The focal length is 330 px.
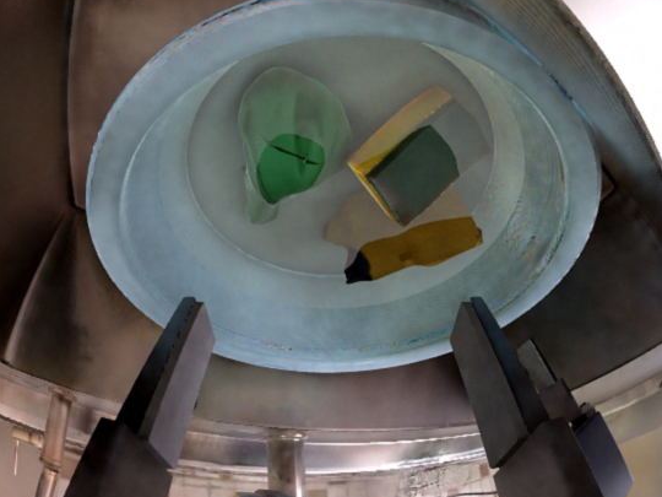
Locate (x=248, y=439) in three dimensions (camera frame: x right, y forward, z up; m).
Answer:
(-0.110, 0.381, -0.253)

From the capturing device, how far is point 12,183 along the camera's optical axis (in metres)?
0.178

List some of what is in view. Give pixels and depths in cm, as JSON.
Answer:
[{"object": "small metal tap", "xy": [54, 453], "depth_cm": 18.7}, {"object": "green cloth", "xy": [293, 157], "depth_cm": 21.3}]

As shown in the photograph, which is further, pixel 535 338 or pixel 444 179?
pixel 535 338

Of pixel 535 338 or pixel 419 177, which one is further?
pixel 535 338

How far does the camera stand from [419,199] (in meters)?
0.238

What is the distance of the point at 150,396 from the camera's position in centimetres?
6.4

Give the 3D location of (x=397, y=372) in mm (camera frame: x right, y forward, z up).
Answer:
(88, 409, -162)

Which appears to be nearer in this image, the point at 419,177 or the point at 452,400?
the point at 419,177

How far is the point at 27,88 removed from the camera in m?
0.155

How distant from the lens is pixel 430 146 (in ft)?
0.696

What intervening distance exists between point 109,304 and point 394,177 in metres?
0.299

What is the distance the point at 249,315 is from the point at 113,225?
0.637ft

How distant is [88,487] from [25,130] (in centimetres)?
27.8

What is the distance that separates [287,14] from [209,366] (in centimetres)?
31.1

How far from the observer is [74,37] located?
175 millimetres

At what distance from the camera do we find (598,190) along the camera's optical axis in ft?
0.502

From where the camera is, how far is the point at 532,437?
0.176 ft
